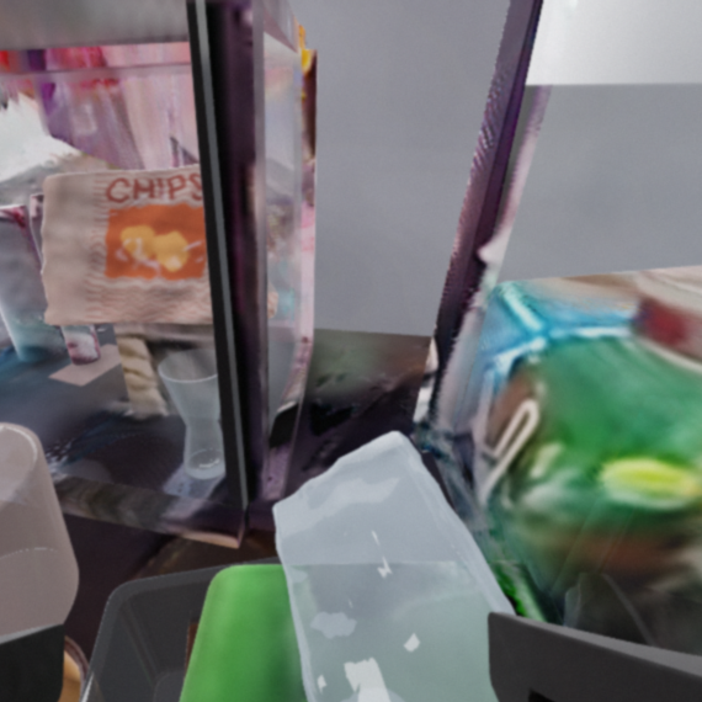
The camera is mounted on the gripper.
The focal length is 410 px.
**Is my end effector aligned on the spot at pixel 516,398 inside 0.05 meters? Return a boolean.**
false

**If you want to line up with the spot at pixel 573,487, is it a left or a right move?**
right

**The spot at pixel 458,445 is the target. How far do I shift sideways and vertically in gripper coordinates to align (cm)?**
right 10.7 centimeters and up 1.7 centimeters

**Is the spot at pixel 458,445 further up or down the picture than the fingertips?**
up

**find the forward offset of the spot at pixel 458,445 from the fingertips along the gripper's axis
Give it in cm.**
17.2 centimeters

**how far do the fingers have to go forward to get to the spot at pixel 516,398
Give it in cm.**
10.1 centimeters

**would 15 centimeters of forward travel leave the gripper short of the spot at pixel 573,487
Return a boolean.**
false

